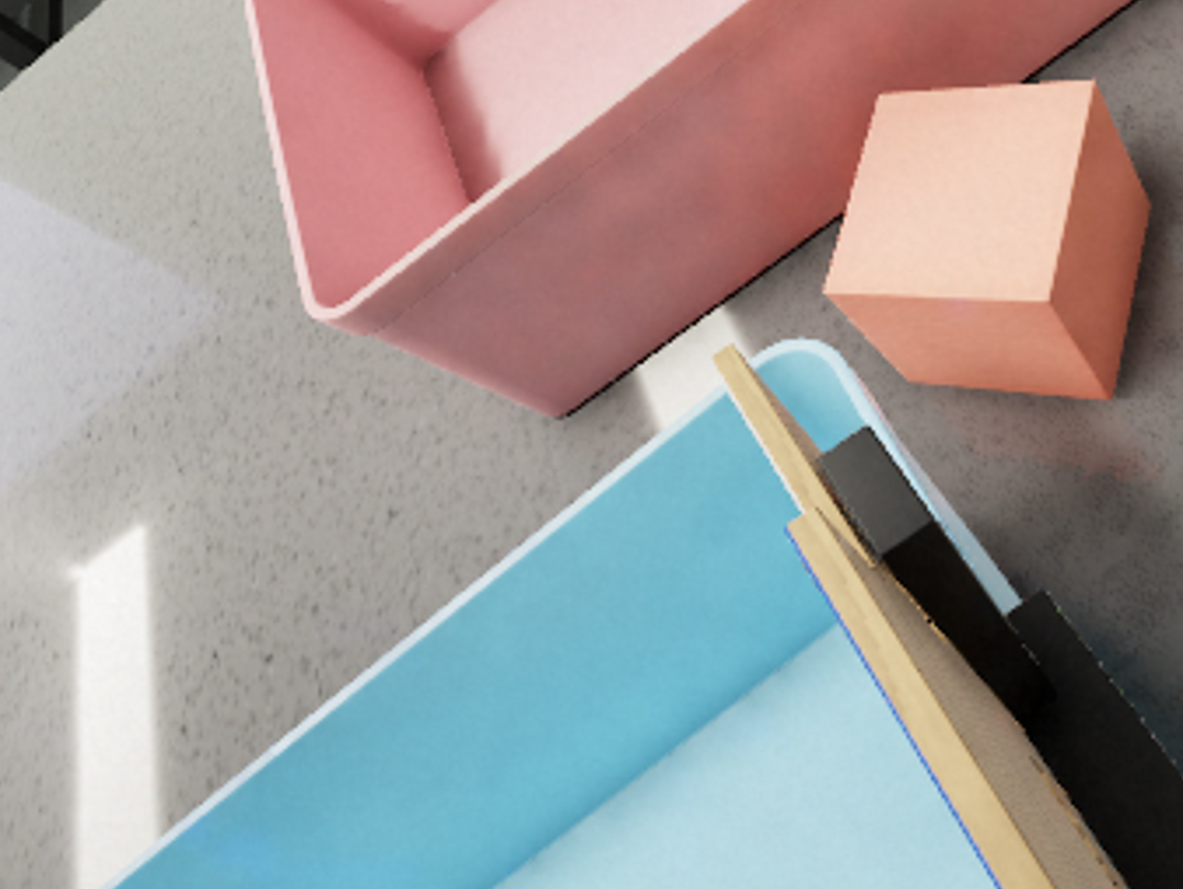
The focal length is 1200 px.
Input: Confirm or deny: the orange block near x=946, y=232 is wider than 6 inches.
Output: No.
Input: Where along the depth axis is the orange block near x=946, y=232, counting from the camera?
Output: 11.9 inches.
